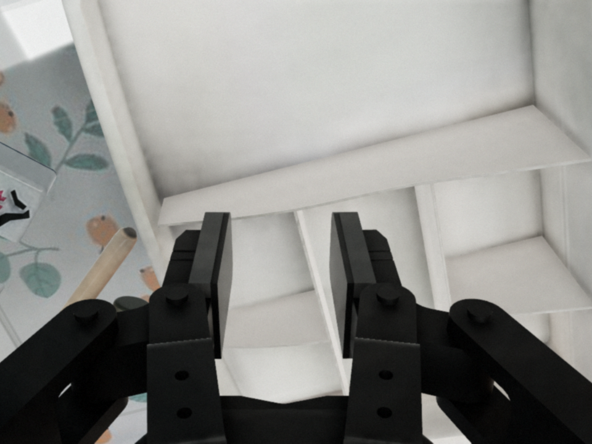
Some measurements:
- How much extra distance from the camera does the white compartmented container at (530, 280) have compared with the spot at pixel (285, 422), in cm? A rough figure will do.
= 15
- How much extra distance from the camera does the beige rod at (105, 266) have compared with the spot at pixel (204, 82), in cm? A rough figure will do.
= 9
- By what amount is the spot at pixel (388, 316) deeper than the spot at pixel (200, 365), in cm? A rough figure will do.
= 2
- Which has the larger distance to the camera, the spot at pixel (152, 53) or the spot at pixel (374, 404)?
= spot at pixel (152, 53)
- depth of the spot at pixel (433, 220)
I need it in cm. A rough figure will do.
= 24
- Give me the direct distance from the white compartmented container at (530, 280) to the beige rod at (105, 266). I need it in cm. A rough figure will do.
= 20
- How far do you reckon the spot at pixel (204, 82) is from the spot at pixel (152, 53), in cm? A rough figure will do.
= 2
